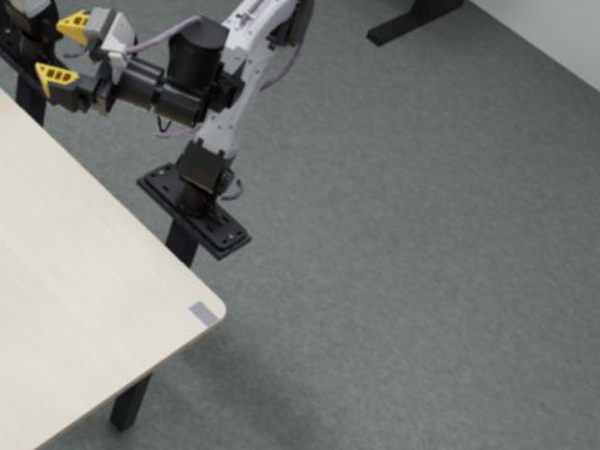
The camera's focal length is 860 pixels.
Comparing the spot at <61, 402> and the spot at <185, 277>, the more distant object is the spot at <185, 277>.
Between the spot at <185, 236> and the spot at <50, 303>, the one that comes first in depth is the spot at <50, 303>.
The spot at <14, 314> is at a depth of 4.0 feet.
